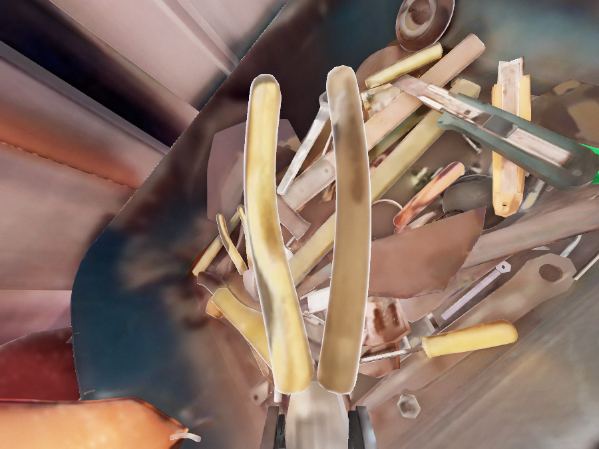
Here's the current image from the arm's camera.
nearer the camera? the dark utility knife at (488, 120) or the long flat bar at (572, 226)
The long flat bar

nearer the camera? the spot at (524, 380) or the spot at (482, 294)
The spot at (524, 380)

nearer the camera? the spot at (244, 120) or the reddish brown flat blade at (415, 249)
The reddish brown flat blade at (415, 249)

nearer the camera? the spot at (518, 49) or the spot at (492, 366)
The spot at (492, 366)

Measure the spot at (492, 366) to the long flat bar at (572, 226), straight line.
Approx. 13.6 cm

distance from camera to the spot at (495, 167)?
Approx. 22.2 cm

